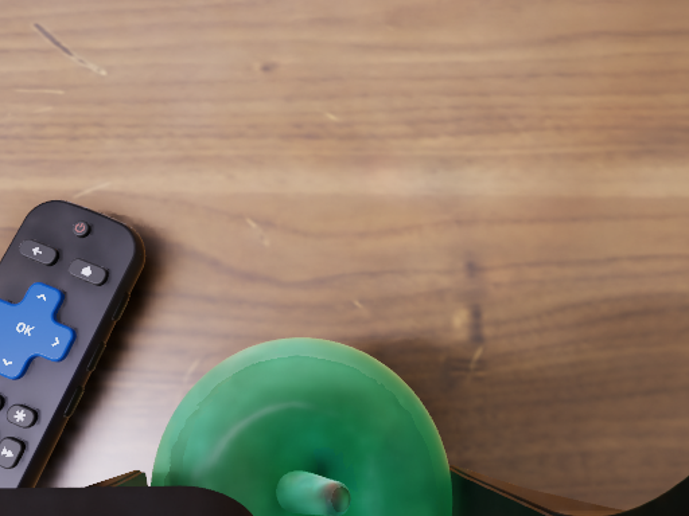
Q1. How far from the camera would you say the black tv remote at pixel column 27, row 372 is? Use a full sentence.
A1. The black tv remote at pixel column 27, row 372 appears at a camera distance of 18 cm.

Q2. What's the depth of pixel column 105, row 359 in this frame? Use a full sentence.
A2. Pixel column 105, row 359 appears at a camera distance of 20 cm.

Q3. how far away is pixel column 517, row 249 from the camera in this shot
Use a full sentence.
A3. Measured from the camera, pixel column 517, row 249 is 22 cm away.

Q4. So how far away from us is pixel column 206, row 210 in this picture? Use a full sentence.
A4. Pixel column 206, row 210 is at a depth of 22 cm.

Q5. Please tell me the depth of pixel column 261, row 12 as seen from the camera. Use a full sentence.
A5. In this image, the depth of pixel column 261, row 12 is roughly 24 cm.

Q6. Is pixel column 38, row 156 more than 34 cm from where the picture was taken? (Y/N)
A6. N

